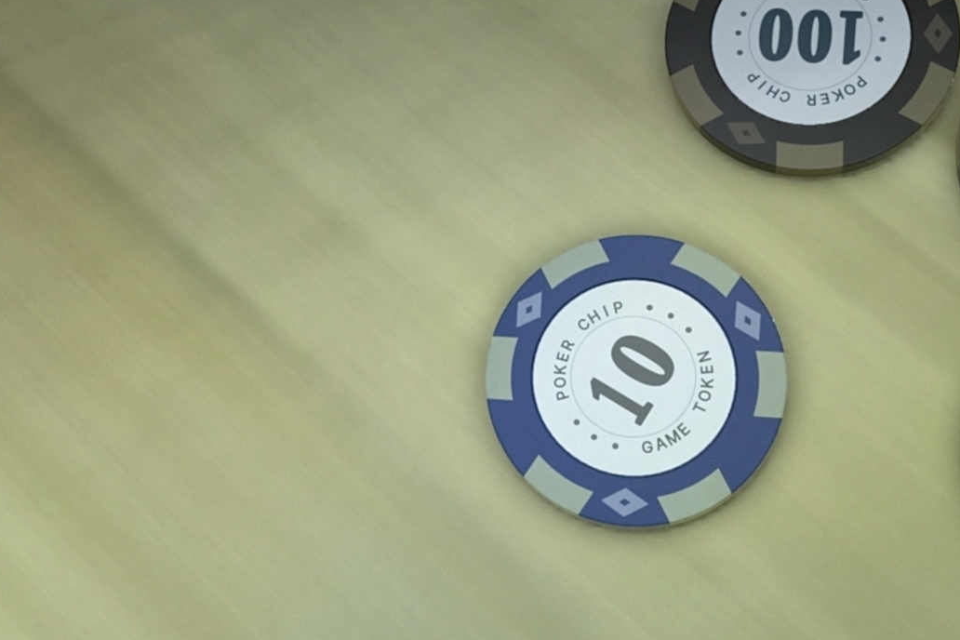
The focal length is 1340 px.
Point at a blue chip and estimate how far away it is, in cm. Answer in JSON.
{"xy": [630, 393], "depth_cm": 18.0}
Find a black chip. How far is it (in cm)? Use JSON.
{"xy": [781, 53], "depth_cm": 18.9}
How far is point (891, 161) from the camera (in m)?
0.18
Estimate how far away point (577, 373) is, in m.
0.18
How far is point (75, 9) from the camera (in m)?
0.22
